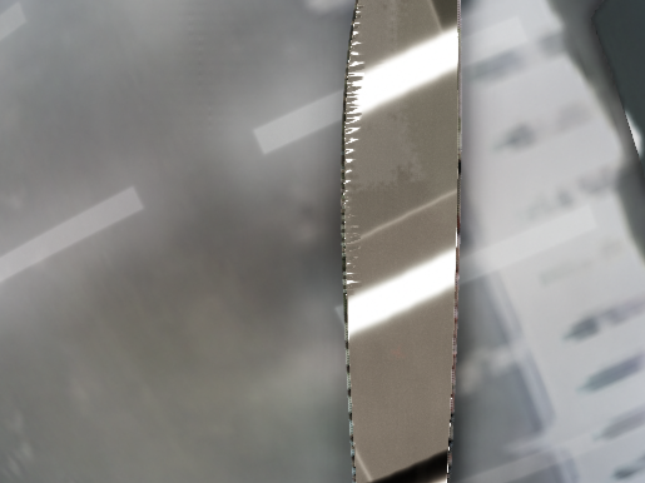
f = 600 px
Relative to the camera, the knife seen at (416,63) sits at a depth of 0.076 meters.
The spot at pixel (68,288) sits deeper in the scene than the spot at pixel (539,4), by 0.024 meters.
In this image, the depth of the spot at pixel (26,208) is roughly 0.096 meters.
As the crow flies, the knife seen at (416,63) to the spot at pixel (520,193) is 0.025 meters.
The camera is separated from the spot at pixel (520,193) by 0.084 meters.
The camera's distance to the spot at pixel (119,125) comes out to 0.090 meters.
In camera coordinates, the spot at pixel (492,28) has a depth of 0.078 meters.
